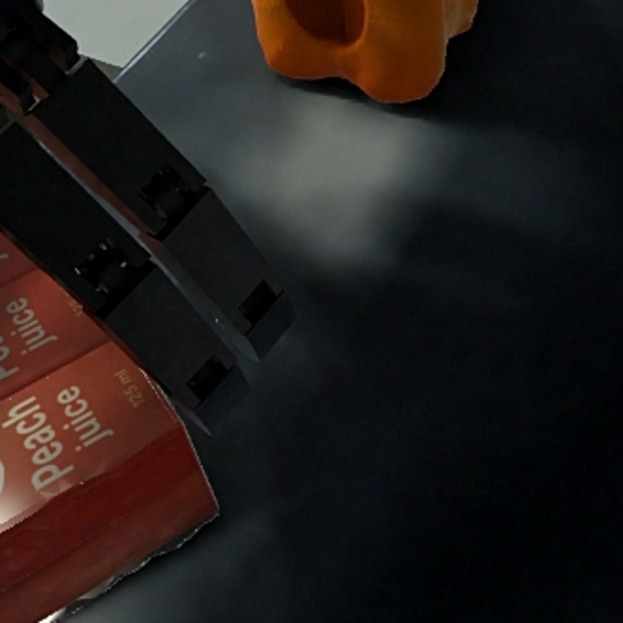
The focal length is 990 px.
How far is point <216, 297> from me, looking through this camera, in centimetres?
Approx. 34.9 centimetres

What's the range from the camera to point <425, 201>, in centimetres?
Approx. 49.0 centimetres

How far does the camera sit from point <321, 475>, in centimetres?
Approx. 40.8 centimetres

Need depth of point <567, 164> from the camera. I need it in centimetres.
Approx. 49.6 centimetres

